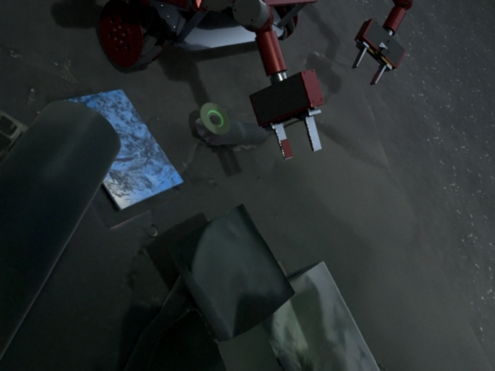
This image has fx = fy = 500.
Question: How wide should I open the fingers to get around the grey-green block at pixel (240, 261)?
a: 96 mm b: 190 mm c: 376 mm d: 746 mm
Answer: b

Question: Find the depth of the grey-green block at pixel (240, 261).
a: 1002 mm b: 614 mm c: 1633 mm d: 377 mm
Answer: a

